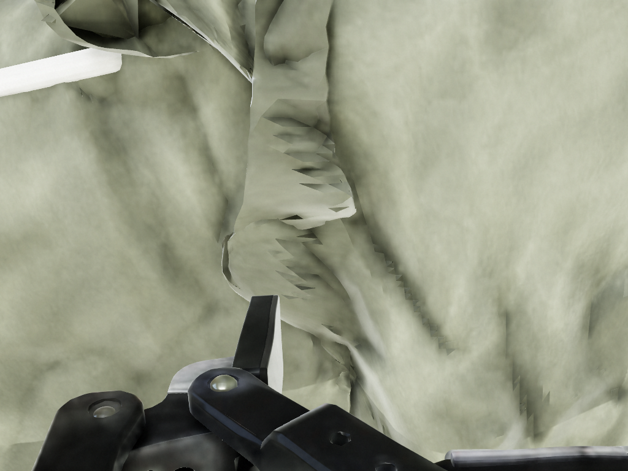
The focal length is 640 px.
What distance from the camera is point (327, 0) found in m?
0.17

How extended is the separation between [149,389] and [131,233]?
0.405 ft

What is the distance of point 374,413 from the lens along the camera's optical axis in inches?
11.83

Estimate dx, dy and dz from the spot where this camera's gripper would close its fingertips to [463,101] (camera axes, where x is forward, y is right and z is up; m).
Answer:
(0.030, 0.012, 0.059)

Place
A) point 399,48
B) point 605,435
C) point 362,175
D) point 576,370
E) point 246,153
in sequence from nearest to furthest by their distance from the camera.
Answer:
point 399,48 → point 362,175 → point 246,153 → point 576,370 → point 605,435

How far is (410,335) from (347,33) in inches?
4.66

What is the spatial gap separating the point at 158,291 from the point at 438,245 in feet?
0.40

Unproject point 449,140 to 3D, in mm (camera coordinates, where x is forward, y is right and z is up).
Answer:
(206, 44, 31)

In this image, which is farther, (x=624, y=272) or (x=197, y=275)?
(x=197, y=275)

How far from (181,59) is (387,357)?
5.45 inches

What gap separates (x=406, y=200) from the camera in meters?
0.22

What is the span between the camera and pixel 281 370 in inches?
5.94

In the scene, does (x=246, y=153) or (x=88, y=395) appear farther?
(x=246, y=153)

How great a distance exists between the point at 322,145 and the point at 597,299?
0.471 feet

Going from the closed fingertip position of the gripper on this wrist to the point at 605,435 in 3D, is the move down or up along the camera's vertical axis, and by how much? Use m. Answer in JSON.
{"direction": "down", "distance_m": 0.076}

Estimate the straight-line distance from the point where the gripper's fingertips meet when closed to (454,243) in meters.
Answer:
0.07

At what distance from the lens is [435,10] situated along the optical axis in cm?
18.2

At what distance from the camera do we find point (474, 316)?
25.0 cm

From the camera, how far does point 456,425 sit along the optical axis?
26.2 cm

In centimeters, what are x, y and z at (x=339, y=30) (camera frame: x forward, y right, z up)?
(18.7, 0.7, 6.0)

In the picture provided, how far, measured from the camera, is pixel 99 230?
10.11 inches

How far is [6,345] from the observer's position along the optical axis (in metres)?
0.32

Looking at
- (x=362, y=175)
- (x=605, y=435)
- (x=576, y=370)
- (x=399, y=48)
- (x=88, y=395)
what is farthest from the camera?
(x=605, y=435)

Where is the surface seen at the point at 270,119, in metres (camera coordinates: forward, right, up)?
(0.179, -0.012, 0.033)

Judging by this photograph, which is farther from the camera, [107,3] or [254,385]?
[107,3]

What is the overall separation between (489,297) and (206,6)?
154 mm

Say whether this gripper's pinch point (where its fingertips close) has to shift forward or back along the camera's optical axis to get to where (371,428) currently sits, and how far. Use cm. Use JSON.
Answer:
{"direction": "back", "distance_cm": 8.0}
